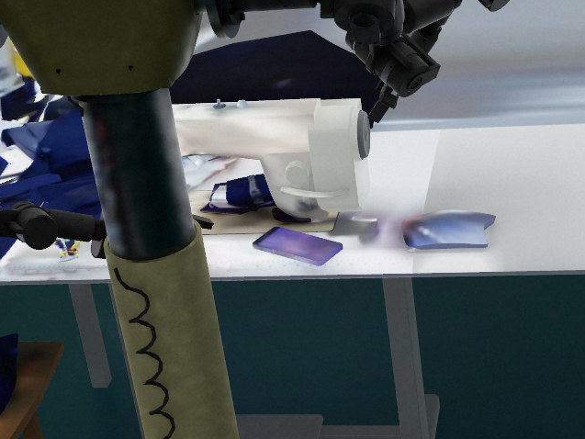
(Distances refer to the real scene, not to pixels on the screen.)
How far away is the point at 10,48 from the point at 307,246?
1.231 m

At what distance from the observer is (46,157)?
3265mm

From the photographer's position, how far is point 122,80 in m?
2.192

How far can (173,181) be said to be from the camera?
2.338 meters

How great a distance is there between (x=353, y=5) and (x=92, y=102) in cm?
42.1

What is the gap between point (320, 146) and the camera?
9.369 feet

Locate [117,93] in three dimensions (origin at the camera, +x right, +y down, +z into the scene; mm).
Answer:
(-252, -181, 2205)

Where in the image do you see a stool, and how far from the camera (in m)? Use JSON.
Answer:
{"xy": [18, 413], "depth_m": 2.860}

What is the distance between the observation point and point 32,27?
217.5cm

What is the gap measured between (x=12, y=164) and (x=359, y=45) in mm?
1099

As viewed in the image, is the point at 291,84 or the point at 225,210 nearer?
the point at 225,210

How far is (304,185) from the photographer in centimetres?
290.0

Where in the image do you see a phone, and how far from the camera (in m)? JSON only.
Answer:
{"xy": [285, 242], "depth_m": 2.864}

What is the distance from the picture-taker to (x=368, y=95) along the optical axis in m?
3.333

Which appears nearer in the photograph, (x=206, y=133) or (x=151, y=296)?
(x=151, y=296)

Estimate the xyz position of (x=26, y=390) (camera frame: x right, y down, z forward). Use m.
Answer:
(-0.507, 0.326, 2.925)

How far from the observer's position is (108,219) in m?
2.366

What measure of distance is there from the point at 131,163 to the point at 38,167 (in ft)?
3.350

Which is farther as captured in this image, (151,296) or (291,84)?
(291,84)

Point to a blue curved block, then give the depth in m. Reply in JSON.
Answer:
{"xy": [421, 232], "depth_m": 2.812}
